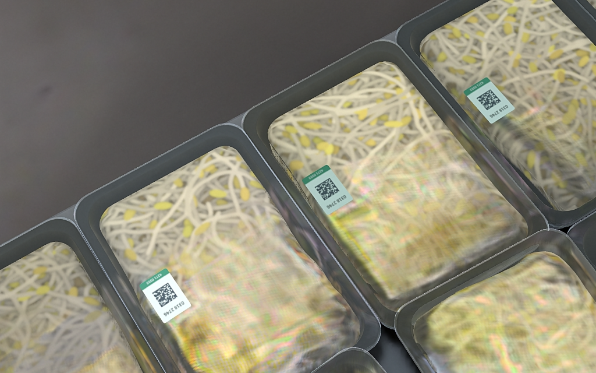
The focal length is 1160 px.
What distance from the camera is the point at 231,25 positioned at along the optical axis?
1861mm

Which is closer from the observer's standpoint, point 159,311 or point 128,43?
point 159,311

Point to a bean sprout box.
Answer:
(362,147)

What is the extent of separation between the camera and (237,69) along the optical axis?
1818mm

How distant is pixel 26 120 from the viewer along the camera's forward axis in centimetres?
178.9

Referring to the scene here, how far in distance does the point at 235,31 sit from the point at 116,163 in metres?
0.296

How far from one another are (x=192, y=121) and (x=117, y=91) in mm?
134

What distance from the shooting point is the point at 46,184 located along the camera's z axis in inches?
68.16

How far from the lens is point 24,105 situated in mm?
1804

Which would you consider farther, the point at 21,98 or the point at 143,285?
the point at 21,98

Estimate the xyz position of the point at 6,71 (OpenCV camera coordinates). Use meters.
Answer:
(-0.460, -0.181, 1.837)

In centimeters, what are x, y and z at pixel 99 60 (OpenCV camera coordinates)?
(-31.3, -19.8, 183.9)

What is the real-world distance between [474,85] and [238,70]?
1080mm

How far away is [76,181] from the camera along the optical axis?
1.731 m

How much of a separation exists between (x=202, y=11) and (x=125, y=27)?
0.127m

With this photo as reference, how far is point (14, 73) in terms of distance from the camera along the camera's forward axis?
183.4 cm

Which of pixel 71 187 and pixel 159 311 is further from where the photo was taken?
pixel 71 187

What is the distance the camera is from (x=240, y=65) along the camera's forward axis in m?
1.821
